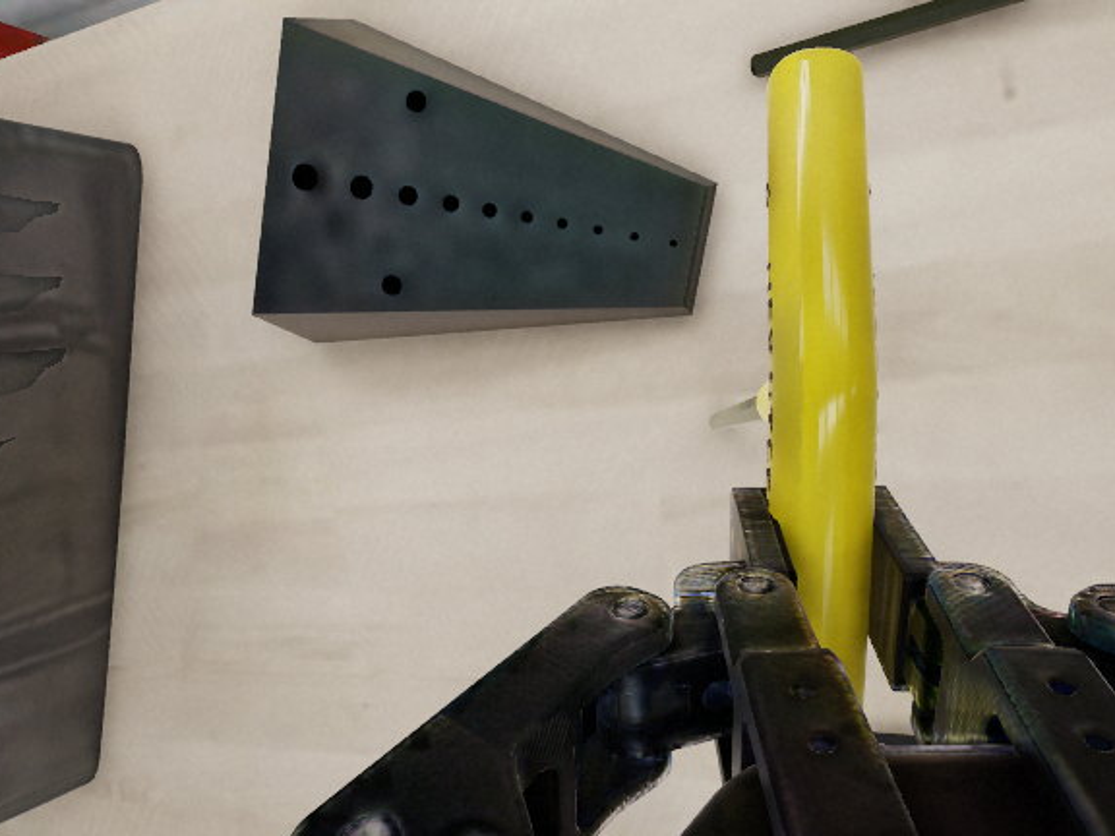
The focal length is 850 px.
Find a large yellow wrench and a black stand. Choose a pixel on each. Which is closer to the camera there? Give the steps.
Large yellow wrench: pixel (813, 343), depth ≈ 14.3 cm
Black stand: pixel (496, 238), depth ≈ 35.7 cm
Compare the depths: 14.3 < 35.7
Answer: large yellow wrench
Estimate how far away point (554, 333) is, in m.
0.381
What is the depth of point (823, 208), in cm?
14.6
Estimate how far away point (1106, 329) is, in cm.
30.3
